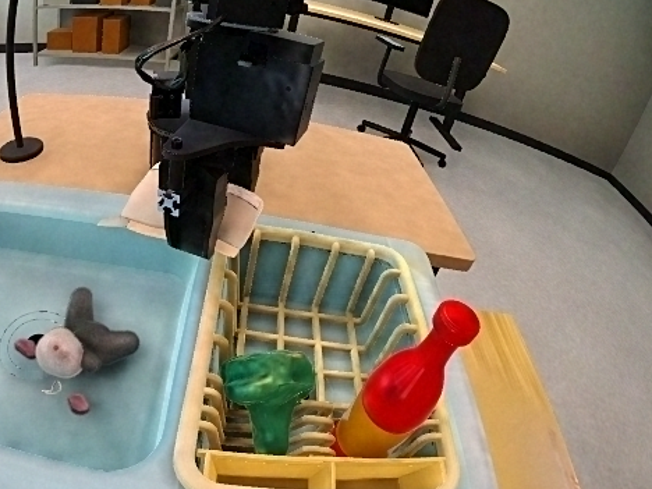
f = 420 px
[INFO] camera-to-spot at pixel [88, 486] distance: 4.9 in
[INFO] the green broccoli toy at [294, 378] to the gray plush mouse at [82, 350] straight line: 4.8 in
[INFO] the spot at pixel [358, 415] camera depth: 7.0 in
